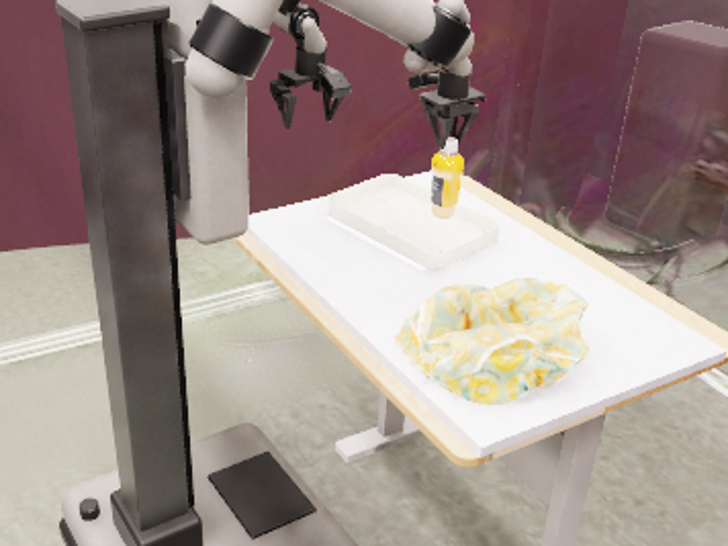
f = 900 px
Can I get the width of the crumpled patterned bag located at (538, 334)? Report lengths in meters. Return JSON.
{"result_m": 0.29}
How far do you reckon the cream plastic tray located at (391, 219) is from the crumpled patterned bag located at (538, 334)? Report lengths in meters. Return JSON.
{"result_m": 0.54}
